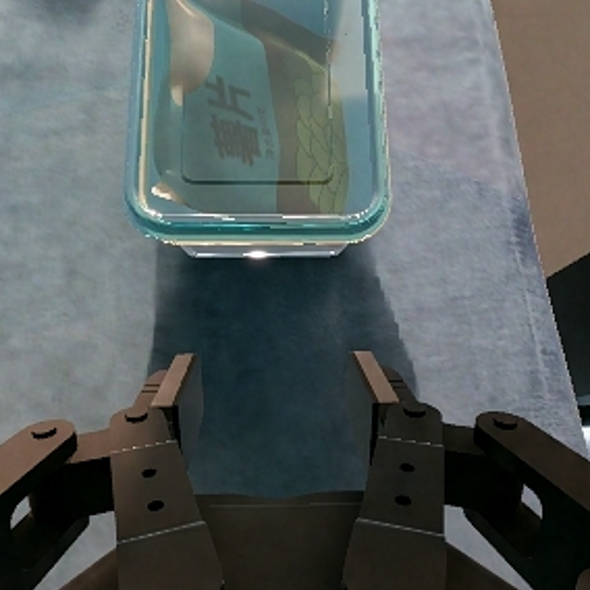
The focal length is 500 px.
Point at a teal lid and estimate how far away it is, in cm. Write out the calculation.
Location: (271, 129)
Edges: (127, 120), (384, 120)
Size in pixels = 384 - 127 = 257 px
Real size ≈ 10.6 cm
Depth = focal length · real size / size in pixels = 500 · 10.6 / 257 = 20.6 cm
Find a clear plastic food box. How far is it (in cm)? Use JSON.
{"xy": [212, 252], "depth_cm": 24.5}
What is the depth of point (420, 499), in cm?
7.7
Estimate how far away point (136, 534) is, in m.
0.070
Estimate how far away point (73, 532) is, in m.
0.109
